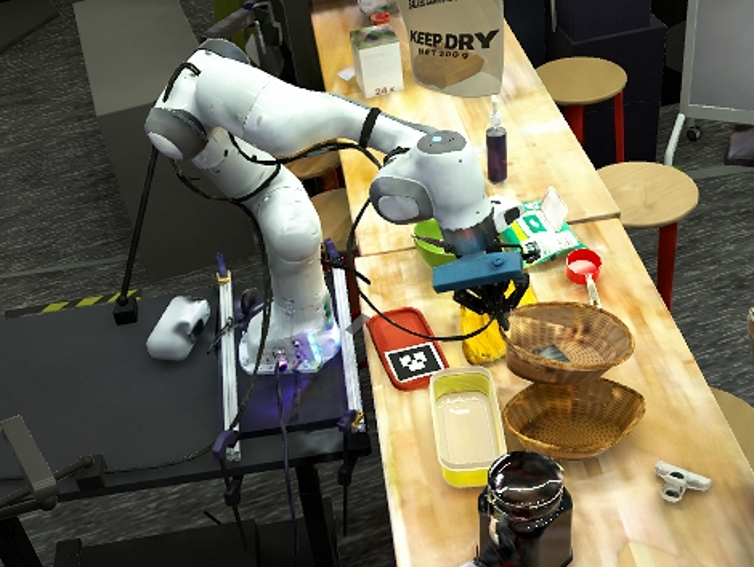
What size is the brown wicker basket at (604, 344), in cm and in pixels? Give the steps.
Real span: about 22.6 cm
Edge pixels: (505, 342), (635, 342)
Apparent span = 635 - 505 = 130 px
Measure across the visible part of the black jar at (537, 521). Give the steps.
Real span: about 13.7 cm
Edge pixels: (478, 521), (572, 521)
Apparent span = 572 - 478 = 94 px
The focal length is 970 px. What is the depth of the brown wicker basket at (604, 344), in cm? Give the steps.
Depth = focal length * real span / apparent span = 970 * 22.6 / 130 = 168.6 cm
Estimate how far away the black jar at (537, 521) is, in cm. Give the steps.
Depth = focal length * real span / apparent span = 970 * 13.7 / 94 = 141.4 cm
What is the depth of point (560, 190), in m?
2.290
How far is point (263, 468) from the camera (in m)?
1.891
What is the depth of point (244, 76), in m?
1.489
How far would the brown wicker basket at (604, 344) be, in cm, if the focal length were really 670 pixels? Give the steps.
Depth = focal length * real span / apparent span = 670 * 22.6 / 130 = 116.5 cm
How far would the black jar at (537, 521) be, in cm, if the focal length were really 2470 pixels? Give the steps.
Depth = focal length * real span / apparent span = 2470 * 13.7 / 94 = 360.0 cm
